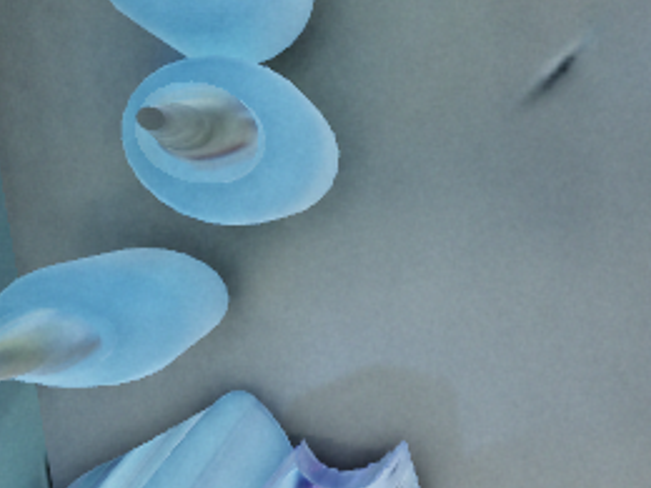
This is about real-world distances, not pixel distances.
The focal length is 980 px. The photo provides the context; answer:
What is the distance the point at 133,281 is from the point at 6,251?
73mm

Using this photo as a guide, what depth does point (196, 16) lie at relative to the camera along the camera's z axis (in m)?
0.185

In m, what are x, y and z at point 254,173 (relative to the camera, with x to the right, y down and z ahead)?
(-0.013, -0.013, 0.178)

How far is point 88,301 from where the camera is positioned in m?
0.182

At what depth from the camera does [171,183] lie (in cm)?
18.1

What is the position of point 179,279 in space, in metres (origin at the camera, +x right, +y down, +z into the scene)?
(-0.031, 0.008, 0.209)

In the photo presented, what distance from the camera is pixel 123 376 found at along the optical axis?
187 mm

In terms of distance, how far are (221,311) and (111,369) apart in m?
0.055

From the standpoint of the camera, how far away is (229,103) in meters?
0.164

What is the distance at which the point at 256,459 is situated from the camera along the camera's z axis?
240 millimetres

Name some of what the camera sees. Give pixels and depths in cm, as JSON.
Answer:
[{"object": "bottle", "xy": [184, 141], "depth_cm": 14.7}]

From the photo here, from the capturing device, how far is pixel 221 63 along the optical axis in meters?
0.183

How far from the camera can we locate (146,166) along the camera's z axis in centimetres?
18.2

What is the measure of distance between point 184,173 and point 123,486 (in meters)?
0.103
